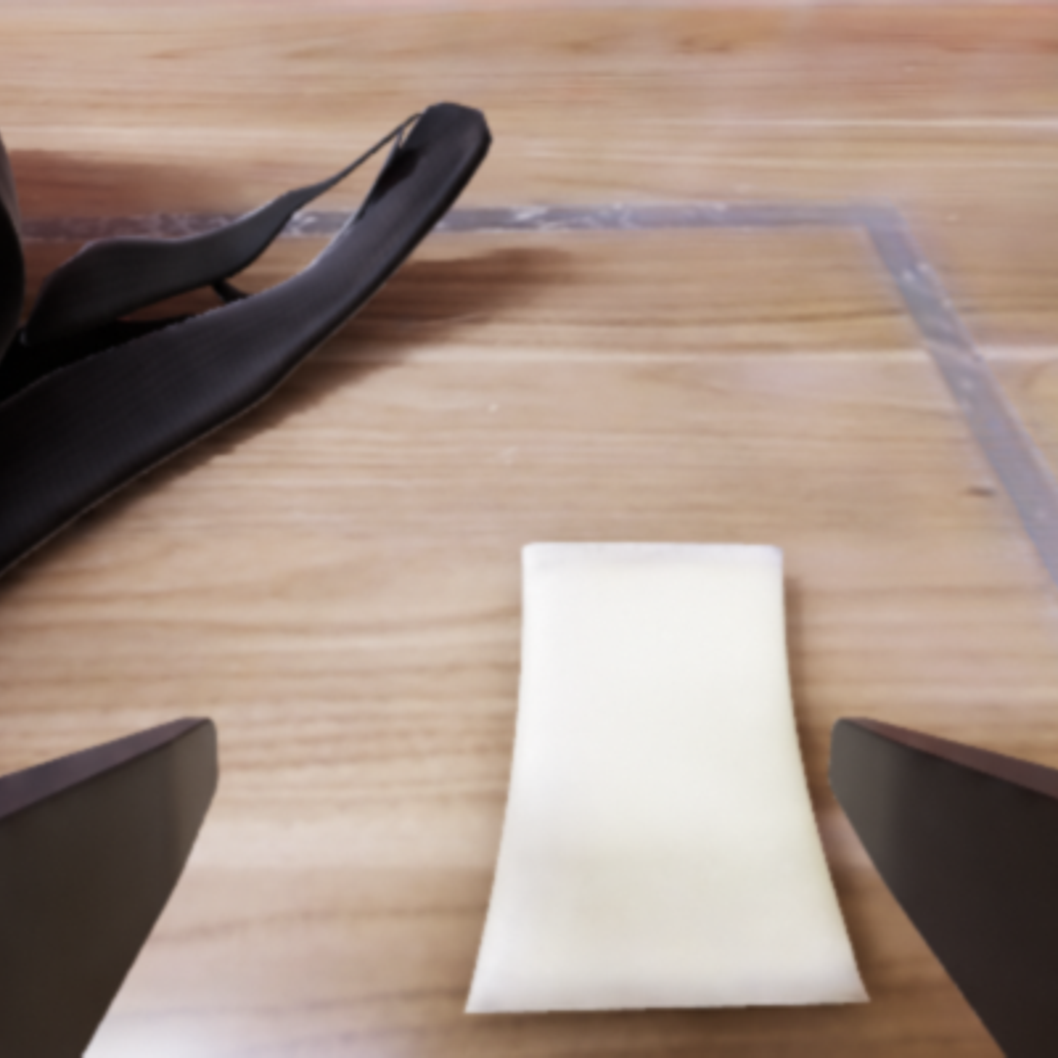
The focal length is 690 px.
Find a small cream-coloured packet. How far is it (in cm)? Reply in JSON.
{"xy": [612, 882], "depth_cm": 14.3}
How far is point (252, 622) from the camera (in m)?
0.207
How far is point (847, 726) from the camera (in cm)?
9.3
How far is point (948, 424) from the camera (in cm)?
24.8
